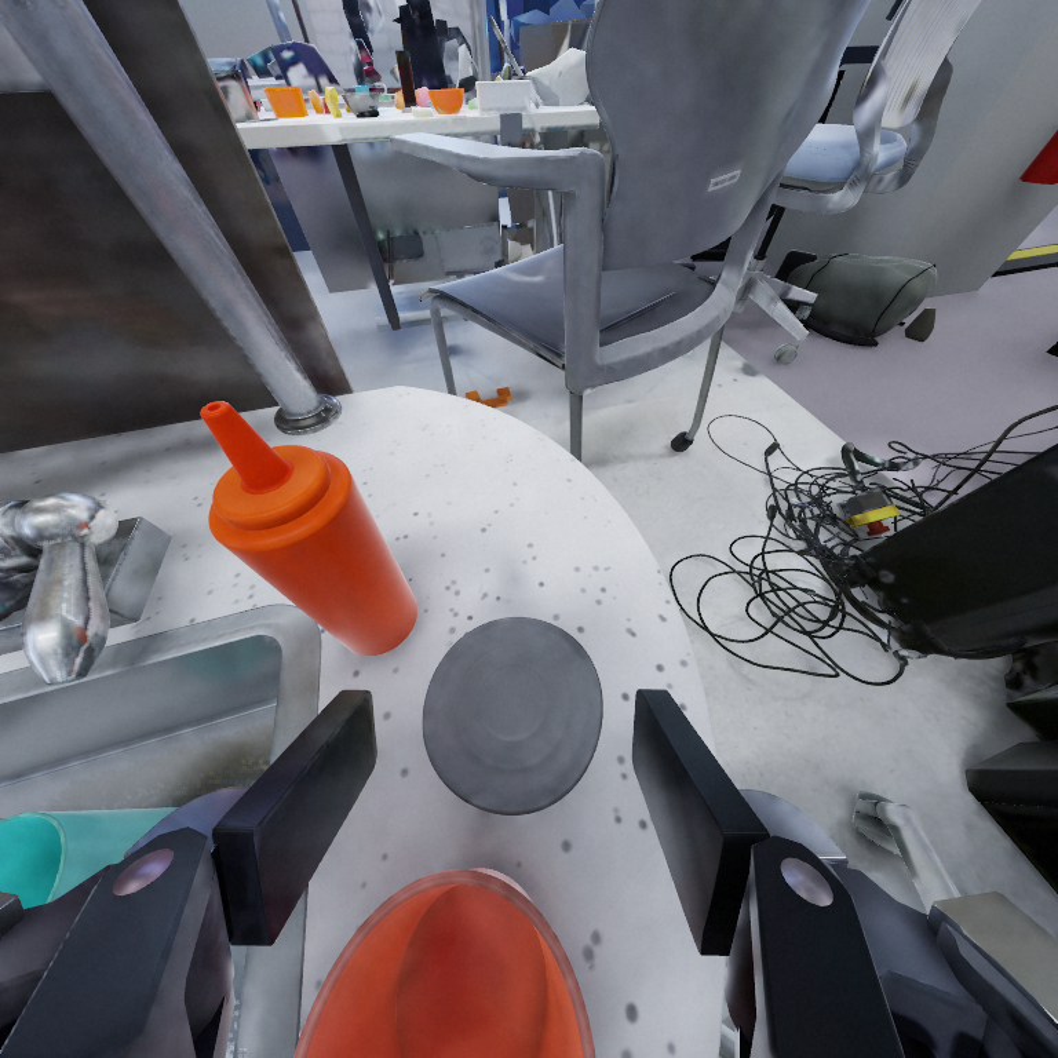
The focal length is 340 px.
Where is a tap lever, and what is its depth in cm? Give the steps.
Position in the image: (79, 525)
Endpoints: (59, 493), (59, 684)
Size in the image = 684 - 493 = 191 px
Actual size: about 7.2 cm
Distance = focal length * actual size / size in the image = 340 * 7.2 / 191 = 12.8 cm
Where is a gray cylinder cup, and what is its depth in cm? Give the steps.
Position in the image: (532, 686)
Endpoints: (428, 687), (597, 743)
Size in the image = sqrt((597 - 428)^2 + (743 - 687)^2) = 178 px
Actual size: about 4.1 cm
Distance = focal length * actual size / size in the image = 340 * 4.1 / 178 = 7.8 cm
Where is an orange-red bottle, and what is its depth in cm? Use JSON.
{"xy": [361, 594], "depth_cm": 10.9}
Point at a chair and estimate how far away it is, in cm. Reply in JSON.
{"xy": [904, 73], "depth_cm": 81.9}
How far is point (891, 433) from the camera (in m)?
1.067
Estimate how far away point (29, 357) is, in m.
0.195
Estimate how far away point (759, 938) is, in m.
0.036
